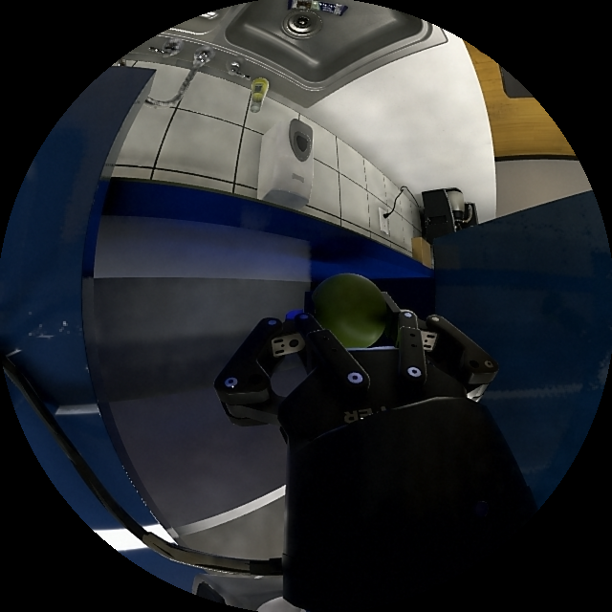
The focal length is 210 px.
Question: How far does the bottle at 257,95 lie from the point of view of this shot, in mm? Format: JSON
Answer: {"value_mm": 381}

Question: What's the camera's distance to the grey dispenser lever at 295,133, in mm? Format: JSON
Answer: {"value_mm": 423}

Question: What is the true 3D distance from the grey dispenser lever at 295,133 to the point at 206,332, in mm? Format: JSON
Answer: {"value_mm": 531}

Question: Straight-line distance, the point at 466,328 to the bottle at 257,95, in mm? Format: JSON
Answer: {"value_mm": 750}

